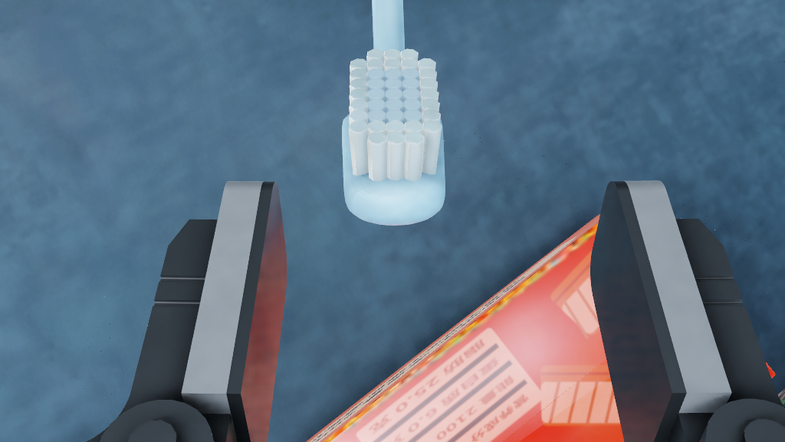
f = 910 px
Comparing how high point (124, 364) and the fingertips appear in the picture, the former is lower.
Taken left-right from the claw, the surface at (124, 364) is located 0.121 m left.
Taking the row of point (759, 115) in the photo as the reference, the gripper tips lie below it.
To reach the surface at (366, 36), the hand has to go left.
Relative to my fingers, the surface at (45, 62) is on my left.
